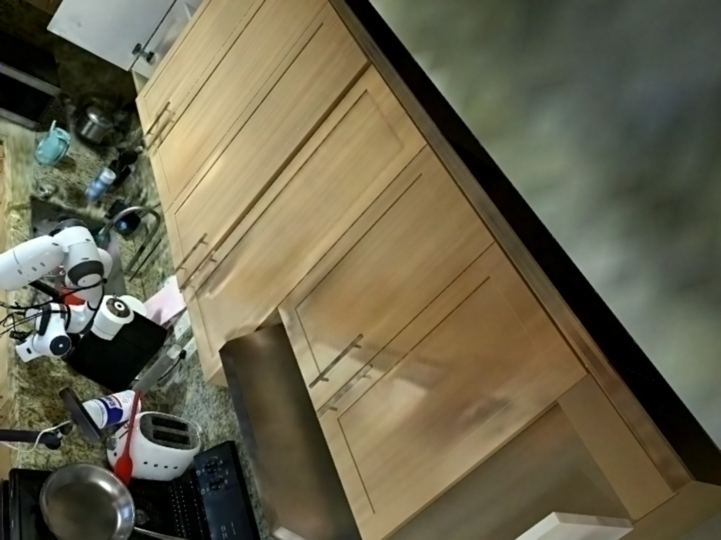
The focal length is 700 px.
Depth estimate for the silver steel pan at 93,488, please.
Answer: 2.28 m
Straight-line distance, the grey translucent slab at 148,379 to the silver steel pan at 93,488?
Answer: 0.53 m
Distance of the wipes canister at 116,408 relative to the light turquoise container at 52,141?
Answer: 1.54 m
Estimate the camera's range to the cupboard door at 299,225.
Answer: 2.09 m
